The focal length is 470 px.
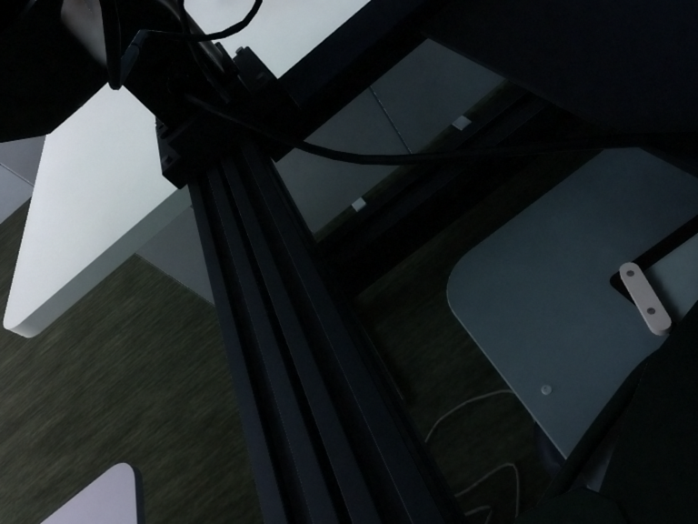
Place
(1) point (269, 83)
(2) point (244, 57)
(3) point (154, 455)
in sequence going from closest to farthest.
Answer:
(1) point (269, 83) < (2) point (244, 57) < (3) point (154, 455)

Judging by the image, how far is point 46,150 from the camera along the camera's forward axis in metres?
0.902

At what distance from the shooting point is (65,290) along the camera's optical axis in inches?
20.86

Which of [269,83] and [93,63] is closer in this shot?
[93,63]

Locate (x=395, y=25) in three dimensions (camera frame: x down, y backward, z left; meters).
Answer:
(-0.169, -0.338, -0.034)

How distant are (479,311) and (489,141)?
12.75 inches

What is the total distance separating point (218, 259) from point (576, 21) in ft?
0.847

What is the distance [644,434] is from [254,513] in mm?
978

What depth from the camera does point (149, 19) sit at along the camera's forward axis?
0.310 metres

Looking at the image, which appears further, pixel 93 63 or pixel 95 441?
pixel 95 441

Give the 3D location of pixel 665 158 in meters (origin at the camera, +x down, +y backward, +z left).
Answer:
(-0.045, -0.205, -0.138)

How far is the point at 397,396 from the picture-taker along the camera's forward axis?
207 millimetres

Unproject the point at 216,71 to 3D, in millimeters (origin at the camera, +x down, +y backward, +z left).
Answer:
(-139, -343, 96)

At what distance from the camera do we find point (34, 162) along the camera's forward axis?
1109mm

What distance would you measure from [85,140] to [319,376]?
2.557 feet

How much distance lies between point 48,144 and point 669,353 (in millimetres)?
1053

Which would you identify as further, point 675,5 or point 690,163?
point 675,5

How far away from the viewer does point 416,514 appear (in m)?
0.153

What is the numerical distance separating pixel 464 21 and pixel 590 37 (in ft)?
0.340

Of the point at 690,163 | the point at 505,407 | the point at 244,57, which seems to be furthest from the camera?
the point at 505,407

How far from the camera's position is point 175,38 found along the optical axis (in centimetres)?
31.0

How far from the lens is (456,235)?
1.254 m

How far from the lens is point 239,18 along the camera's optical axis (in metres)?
0.726
